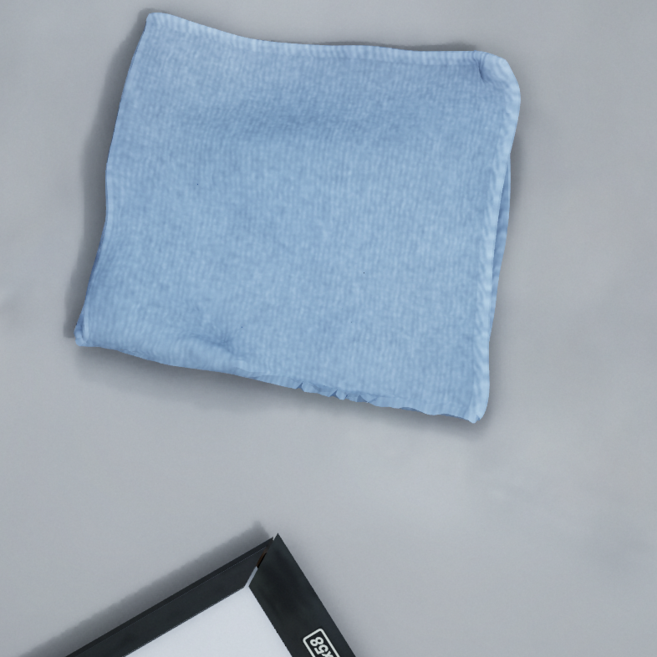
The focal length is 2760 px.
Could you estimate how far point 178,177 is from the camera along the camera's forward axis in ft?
3.454

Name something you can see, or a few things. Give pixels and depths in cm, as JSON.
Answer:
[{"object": "blue towel", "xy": [268, 190], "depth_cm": 105.1}]

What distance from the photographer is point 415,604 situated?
1.008 metres

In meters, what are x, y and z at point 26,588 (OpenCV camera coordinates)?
(-0.111, 0.095, 1.009)

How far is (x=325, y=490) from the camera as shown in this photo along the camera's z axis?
3.358ft

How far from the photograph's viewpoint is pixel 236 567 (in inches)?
39.18

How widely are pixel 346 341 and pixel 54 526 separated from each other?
0.423 feet

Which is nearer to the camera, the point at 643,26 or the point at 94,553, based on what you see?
the point at 94,553

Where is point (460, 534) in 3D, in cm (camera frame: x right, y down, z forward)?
(4.9, 7.6, 101.8)

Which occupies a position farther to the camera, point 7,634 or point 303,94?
point 303,94

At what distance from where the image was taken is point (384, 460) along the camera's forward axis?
1028 mm

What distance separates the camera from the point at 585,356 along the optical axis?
104.3 centimetres

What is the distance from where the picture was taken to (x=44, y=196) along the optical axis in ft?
3.491

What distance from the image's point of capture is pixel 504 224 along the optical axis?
1.059m

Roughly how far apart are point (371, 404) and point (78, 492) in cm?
11.4

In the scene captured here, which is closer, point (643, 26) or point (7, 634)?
point (7, 634)

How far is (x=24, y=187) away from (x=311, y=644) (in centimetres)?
21.6
